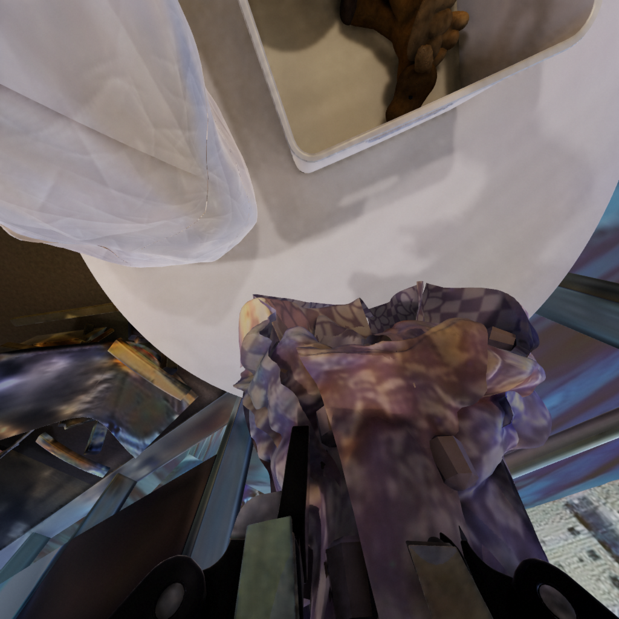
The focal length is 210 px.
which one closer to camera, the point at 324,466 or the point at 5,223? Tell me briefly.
The point at 324,466 is closer to the camera.
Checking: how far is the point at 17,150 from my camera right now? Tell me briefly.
Looks like 7.2 centimeters.
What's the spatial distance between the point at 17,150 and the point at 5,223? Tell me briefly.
Looks like 12.0 centimeters.
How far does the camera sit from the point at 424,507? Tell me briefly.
Depth: 5.6 centimeters.
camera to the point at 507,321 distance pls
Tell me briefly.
It's 13.1 centimeters away.
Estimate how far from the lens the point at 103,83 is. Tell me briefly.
The point at 103,83 sits about 7.7 centimeters away.
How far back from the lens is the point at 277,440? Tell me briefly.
Maybe 10.6 centimeters.
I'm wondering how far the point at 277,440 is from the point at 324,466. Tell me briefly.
approx 2.9 centimeters
